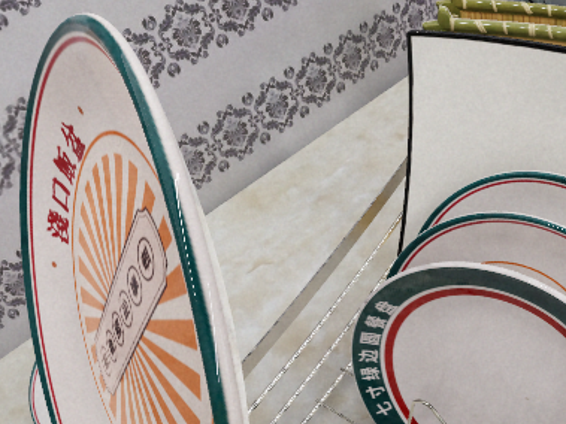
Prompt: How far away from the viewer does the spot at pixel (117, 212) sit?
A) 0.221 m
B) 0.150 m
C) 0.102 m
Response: B

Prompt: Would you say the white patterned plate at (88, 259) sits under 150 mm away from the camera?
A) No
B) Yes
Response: A

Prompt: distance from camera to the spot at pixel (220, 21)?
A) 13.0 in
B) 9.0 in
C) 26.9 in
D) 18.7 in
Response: D

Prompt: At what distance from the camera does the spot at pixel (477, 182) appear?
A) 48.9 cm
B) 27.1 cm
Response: B

